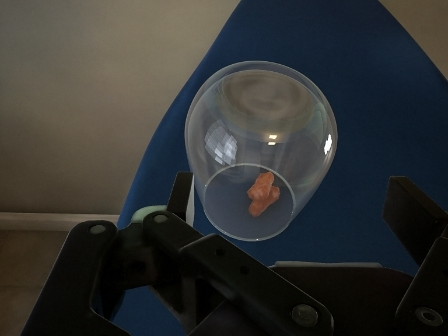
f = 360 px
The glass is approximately 3 inches in width.
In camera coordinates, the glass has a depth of 7 inches.
